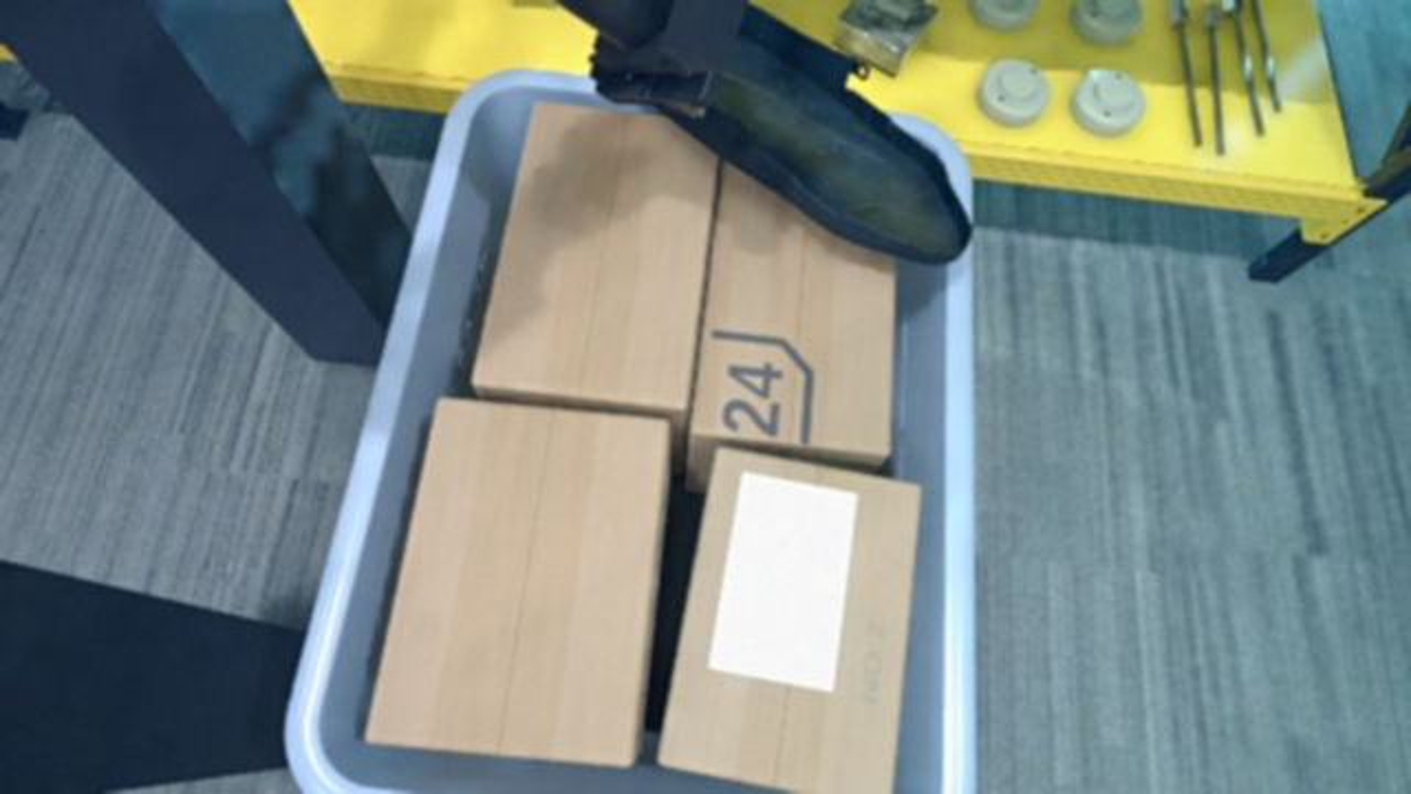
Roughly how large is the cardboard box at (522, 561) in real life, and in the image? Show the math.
Actual span ≈ 22.6 cm
Opposite edges: (502, 756), (539, 406)
Span in pixels = √((539 - 502)² + (756 - 406)²) = 352 px
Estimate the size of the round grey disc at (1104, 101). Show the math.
Actual span ≈ 9.0 cm
Opposite edges: (1077, 83), (1136, 123)
Span in pixels = √((1136 - 1077)² + (123 - 83)²) = 71 px
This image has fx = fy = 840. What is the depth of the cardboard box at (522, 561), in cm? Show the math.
Depth = focal length · actual span / span in pixels = 840 · 22.6 / 352 = 53.9 cm
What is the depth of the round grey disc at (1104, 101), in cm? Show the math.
Depth = focal length · actual span / span in pixels = 840 · 9.0 / 71 = 106.5 cm
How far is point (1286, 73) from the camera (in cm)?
114.8
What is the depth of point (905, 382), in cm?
71.3
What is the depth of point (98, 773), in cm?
60.4
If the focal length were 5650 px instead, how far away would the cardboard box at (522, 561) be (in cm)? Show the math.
Depth = focal length · actual span / span in pixels = 5650 · 22.6 / 352 = 362.8 cm
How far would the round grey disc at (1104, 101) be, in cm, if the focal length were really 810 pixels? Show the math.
Depth = focal length · actual span / span in pixels = 810 · 9.0 / 71 = 102.7 cm
